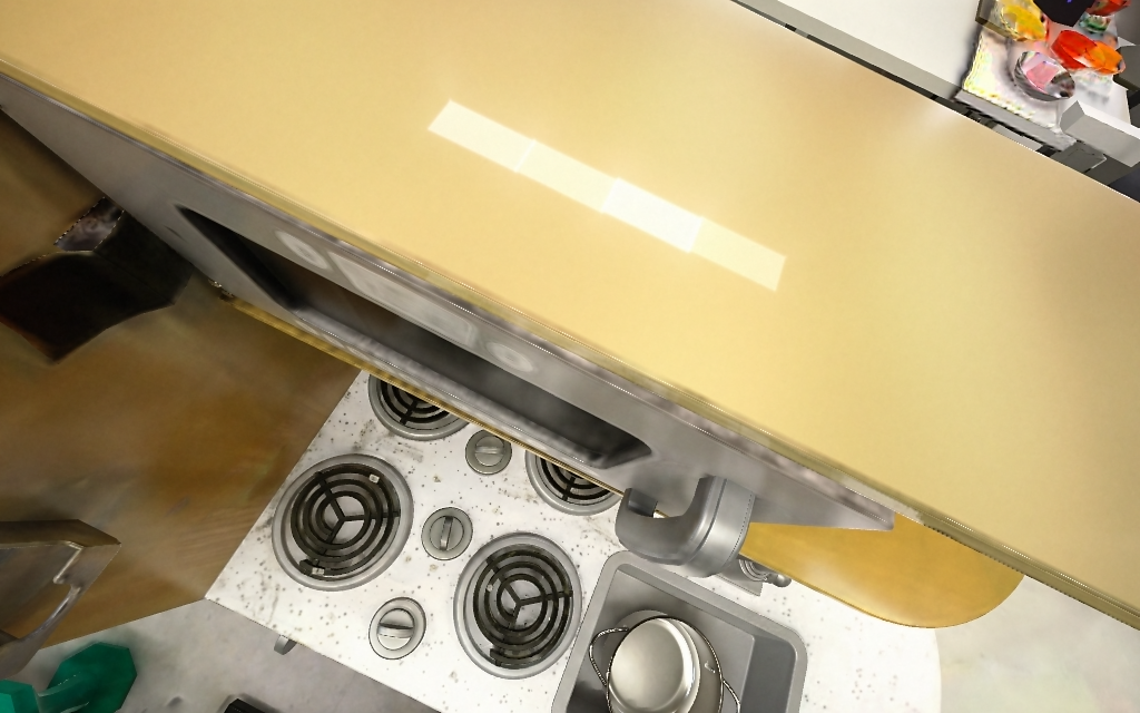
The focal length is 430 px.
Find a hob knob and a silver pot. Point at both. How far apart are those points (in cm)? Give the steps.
Hob knob: pixel (391, 633), depth ≈ 40.8 cm
Silver pot: pixel (629, 674), depth ≈ 50.4 cm
Gap across the image ≈ 26.5 cm
Depth gap = 50.4 - 40.8 = 9.6 cm
Total distance = √(gap across the image² + depth gap²) = √(26.5² + 9.6²) = 28.2 cm
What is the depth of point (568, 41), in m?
0.139
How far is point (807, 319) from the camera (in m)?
0.118
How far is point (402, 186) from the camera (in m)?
0.111
